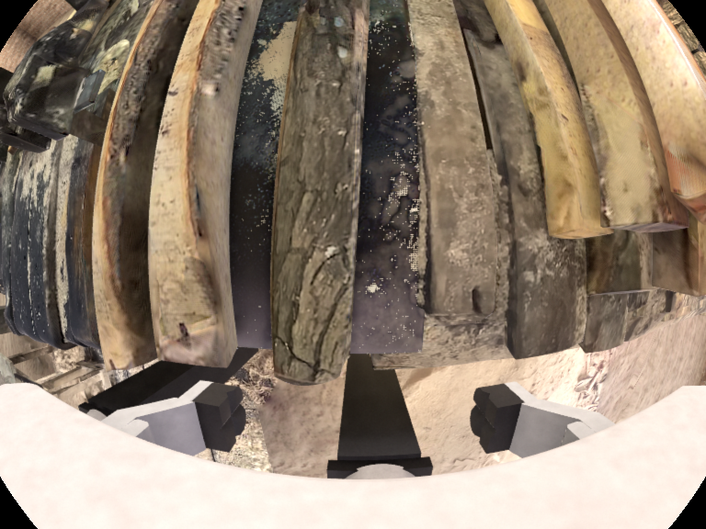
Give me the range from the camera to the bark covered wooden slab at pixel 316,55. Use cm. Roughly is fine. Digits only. 33
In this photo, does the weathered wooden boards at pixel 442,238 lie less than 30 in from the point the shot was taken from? Yes
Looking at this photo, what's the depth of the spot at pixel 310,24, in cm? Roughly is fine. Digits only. 34
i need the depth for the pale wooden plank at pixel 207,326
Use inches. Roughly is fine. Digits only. 11
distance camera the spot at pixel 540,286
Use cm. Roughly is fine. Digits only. 36
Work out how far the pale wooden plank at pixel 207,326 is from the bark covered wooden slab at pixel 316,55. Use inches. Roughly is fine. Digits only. 15
